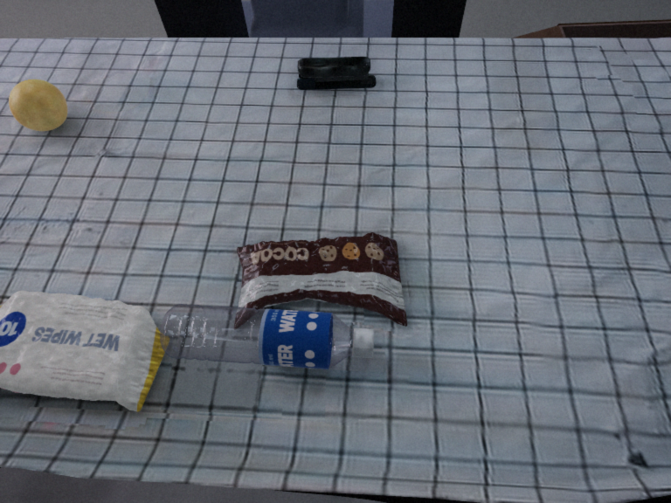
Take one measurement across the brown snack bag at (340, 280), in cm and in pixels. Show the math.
Real span ≈ 19.1 cm
Edge pixels: (242, 284), (400, 279)
Apparent span = √((400 − 242)² + (284 − 279)²) = 158 px
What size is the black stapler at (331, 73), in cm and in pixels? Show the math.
Real span ≈ 10.6 cm
Edge pixels: (298, 74), (368, 72)
Apparent span = √((368 − 298)² + (74 − 72)²) = 70 px
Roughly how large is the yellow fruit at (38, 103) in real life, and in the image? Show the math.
Real span ≈ 7.2 cm
Edge pixels: (38, 79), (38, 130)
Apparent span = 130 − 79 = 51 px
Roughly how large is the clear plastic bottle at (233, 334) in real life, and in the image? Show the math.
Real span ≈ 20.2 cm
Edge pixels: (160, 330), (352, 342)
Apparent span = √((352 − 160)² + (342 − 330)²) = 192 px
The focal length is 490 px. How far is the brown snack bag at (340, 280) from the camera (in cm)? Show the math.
Distance = focal length × real span ÷ apparent span = 490 × 19.1 ÷ 158 = 59.2 cm
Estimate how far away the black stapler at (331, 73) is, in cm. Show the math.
Distance = focal length × real span ÷ apparent span = 490 × 10.6 ÷ 70 = 74.2 cm
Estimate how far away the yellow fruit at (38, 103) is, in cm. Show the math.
Distance = focal length × real span ÷ apparent span = 490 × 7.2 ÷ 51 = 69.2 cm
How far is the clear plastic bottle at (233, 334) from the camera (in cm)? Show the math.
Distance = focal length × real span ÷ apparent span = 490 × 20.2 ÷ 192 = 51.6 cm
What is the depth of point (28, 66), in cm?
83.0
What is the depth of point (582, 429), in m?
0.501
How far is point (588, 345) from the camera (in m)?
0.546
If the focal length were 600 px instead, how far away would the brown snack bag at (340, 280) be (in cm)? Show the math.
Distance = focal length × real span ÷ apparent span = 600 × 19.1 ÷ 158 = 72.5 cm
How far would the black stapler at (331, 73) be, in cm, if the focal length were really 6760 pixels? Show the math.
Distance = focal length × real span ÷ apparent span = 6760 × 10.6 ÷ 70 = 1023.7 cm
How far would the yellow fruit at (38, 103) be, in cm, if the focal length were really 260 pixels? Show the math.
Distance = focal length × real span ÷ apparent span = 260 × 7.2 ÷ 51 = 36.7 cm
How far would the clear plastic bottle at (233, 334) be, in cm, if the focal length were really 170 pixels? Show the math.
Distance = focal length × real span ÷ apparent span = 170 × 20.2 ÷ 192 = 17.9 cm
